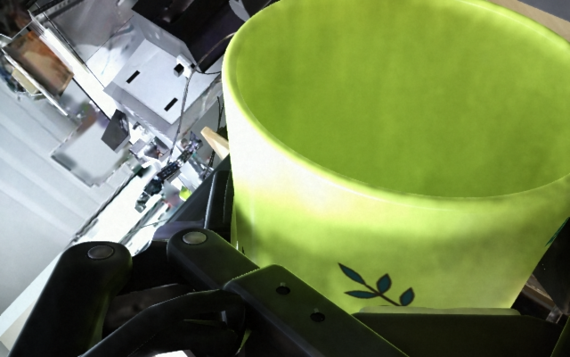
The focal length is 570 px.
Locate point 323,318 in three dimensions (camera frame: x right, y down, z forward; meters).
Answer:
(0.006, 0.023, 0.092)

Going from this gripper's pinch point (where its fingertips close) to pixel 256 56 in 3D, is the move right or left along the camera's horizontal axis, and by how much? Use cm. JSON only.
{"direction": "left", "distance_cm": 3.5}

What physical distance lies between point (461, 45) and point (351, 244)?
3.22 inches

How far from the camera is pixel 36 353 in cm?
8.7

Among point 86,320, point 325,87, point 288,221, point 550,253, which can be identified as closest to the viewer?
point 86,320

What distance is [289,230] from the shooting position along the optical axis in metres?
0.12

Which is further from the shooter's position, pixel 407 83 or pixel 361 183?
pixel 407 83

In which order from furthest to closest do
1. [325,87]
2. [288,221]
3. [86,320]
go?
[325,87] > [288,221] > [86,320]

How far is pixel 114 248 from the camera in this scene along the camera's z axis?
0.380 ft

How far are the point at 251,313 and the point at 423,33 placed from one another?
0.343 ft

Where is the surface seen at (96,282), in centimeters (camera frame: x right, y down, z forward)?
(-3.5, 1.9, 10.5)

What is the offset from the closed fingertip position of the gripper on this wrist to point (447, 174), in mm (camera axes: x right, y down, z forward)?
(26, -5, 9)

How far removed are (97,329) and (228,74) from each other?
58 mm

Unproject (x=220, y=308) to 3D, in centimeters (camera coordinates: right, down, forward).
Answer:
(-1.0, 2.0, 8.8)

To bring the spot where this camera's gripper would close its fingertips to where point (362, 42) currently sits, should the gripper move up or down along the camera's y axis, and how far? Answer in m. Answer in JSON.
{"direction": "up", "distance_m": 0.043}

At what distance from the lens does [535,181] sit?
0.495 ft

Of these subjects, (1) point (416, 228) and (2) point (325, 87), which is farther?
(2) point (325, 87)

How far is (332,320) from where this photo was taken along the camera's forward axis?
9.0cm

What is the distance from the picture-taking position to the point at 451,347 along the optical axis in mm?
95

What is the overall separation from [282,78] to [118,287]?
0.08 meters

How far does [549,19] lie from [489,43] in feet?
5.30

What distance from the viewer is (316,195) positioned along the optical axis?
104mm

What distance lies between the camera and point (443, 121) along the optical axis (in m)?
0.18

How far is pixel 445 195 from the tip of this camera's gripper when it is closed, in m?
0.03

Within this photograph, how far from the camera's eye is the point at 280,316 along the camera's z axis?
91mm

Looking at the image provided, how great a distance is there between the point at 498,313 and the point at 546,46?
0.243 ft

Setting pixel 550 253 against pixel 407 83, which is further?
pixel 407 83
